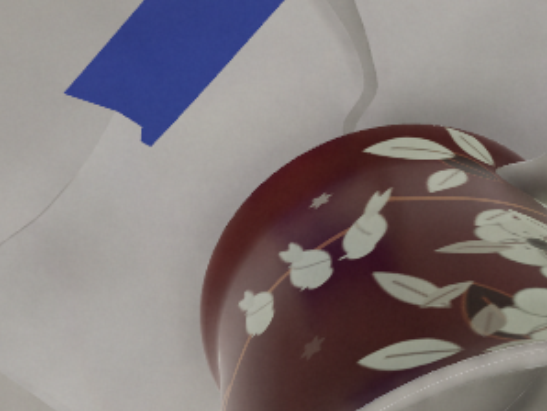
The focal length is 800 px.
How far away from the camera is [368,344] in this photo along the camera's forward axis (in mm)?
106

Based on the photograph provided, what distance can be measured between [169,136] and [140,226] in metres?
0.03

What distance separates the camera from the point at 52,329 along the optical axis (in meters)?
0.21

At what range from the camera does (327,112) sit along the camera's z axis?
0.20m

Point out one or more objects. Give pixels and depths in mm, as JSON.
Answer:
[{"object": "red cup", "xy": [470, 333], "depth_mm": 99}]

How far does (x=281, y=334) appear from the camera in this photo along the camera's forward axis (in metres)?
0.12

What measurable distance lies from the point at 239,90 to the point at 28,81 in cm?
5.0

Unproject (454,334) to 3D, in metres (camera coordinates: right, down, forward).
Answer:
(0.023, 0.016, 0.099)

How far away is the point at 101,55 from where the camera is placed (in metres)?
0.19

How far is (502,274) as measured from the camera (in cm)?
11.2

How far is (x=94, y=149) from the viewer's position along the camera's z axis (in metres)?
0.20

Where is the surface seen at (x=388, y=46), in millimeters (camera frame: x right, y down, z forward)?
(28, -38, 194)

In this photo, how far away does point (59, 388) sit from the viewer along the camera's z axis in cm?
22.1
